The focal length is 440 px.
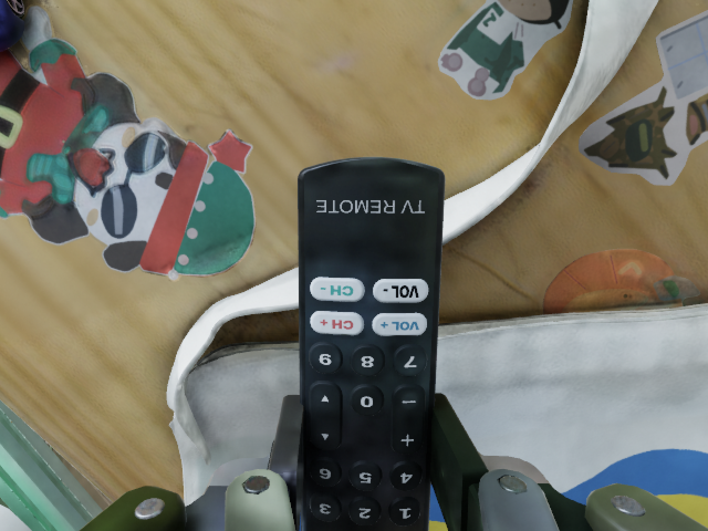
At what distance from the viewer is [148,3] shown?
16.0 centimetres

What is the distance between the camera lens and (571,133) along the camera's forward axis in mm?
175

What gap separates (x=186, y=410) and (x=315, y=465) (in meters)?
0.072

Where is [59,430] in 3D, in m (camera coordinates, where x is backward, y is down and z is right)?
(-0.189, 0.075, -0.134)

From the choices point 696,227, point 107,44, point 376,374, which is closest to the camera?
point 376,374

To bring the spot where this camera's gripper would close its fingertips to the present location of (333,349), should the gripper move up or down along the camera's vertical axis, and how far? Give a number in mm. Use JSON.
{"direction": "up", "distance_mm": 26}

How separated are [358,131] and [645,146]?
0.365ft

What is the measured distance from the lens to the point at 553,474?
190 millimetres

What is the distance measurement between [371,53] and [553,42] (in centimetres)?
6.8

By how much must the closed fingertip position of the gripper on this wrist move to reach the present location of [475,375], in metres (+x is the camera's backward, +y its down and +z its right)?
(-0.048, -0.003, 0.046)

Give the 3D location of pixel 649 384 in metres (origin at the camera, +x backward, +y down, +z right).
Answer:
(-0.185, 0.048, 0.119)

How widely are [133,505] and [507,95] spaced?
0.175 meters

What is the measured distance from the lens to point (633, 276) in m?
0.186

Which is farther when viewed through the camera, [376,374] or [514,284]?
[514,284]

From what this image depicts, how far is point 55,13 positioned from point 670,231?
0.839 ft

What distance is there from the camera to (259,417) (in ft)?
0.593

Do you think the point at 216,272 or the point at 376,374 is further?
the point at 216,272

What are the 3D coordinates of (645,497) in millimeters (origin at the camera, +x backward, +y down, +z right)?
(-83, 42, 53)

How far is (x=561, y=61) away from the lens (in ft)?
0.558

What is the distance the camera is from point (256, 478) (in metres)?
0.084

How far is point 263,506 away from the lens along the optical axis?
0.254ft

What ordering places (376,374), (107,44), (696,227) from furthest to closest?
(696,227) > (107,44) > (376,374)

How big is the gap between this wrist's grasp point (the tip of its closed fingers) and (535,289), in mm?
98

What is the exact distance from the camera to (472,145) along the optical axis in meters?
0.174

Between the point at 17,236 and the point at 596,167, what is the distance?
238 millimetres

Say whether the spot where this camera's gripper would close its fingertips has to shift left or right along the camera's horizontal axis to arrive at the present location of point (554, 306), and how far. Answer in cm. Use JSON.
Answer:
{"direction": "right", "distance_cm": 8.0}
